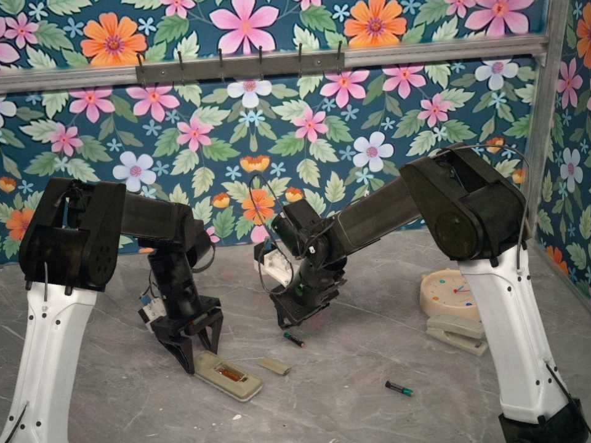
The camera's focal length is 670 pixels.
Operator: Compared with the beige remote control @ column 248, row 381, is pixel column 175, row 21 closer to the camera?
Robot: No.
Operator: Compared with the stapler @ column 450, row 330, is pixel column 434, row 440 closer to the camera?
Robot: Yes.
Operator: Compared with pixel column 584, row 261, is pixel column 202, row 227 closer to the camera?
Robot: Yes.
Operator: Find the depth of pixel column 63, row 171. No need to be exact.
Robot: 1.4 m.
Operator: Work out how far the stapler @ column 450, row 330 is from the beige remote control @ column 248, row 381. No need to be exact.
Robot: 0.3 m.
